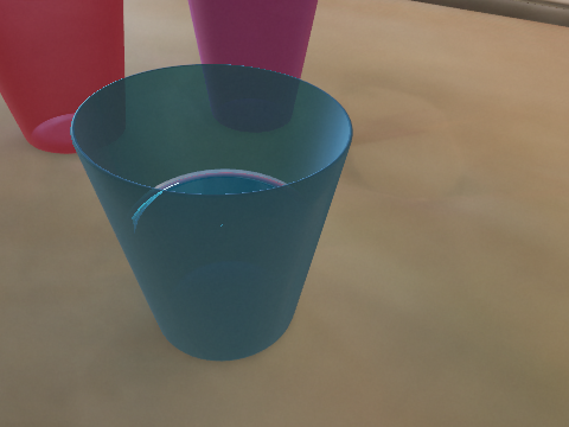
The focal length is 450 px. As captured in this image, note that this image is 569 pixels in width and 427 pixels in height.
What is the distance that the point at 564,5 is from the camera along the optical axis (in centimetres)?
54.9

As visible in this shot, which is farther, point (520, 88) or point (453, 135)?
point (520, 88)

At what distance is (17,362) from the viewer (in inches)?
6.28

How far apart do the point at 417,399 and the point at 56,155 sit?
22.1cm

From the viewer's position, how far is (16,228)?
21.1cm

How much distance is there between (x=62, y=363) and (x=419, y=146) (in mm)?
229

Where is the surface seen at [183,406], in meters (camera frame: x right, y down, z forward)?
(-0.032, 0.063, 0.149)

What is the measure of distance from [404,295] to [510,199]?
106 mm

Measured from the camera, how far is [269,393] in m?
0.153

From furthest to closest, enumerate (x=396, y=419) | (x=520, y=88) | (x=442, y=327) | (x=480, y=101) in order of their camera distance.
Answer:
(x=520, y=88), (x=480, y=101), (x=442, y=327), (x=396, y=419)

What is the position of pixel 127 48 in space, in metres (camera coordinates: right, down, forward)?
(-0.130, -0.138, 0.386)

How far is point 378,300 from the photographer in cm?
18.7

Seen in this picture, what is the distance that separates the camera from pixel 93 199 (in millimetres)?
229

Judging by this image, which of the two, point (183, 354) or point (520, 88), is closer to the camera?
point (183, 354)

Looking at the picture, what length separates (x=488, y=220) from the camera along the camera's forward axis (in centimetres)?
23.3

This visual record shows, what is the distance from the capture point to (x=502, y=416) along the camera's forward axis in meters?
0.149

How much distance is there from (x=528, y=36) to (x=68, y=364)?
55.5 cm

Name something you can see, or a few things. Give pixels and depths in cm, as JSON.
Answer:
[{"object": "blue cup", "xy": [235, 224], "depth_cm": 10.8}]
